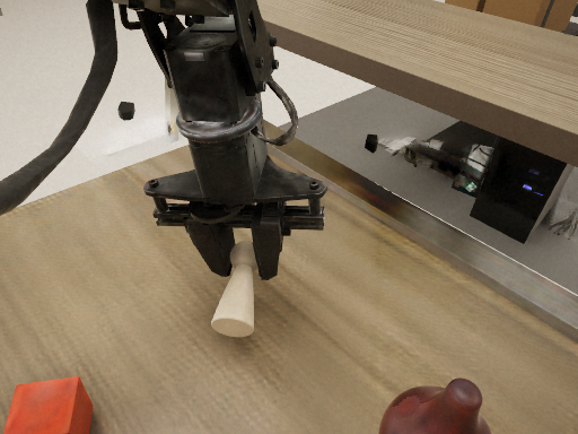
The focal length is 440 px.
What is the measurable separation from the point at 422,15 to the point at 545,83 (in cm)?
14.7

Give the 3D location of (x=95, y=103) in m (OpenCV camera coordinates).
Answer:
(-0.050, -0.029, 0.113)

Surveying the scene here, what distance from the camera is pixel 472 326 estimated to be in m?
0.286

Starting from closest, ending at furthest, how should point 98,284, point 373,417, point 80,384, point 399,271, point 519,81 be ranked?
point 80,384 → point 373,417 → point 519,81 → point 98,284 → point 399,271

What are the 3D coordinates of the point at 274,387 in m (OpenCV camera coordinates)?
(-0.008, 0.096, 0.246)

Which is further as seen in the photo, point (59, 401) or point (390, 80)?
point (390, 80)

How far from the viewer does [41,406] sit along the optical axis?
0.201 m

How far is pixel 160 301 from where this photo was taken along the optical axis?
0.289 meters

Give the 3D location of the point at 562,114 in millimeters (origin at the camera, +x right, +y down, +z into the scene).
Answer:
(145, -54, 231)

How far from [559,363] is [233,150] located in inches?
9.28

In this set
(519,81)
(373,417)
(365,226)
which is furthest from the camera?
(365,226)

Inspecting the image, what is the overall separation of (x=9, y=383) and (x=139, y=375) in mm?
69

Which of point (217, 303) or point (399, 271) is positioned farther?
point (399, 271)

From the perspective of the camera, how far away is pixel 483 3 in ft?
4.754

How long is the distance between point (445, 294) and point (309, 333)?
0.104m

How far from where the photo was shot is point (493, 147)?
1.561 m

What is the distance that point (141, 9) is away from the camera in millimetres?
146

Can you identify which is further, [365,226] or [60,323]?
[365,226]

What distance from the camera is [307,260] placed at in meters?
0.325

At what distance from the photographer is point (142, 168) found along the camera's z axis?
407 millimetres

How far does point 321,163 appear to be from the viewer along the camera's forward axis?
431 millimetres

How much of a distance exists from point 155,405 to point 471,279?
0.229 m

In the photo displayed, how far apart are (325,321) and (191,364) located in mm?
88
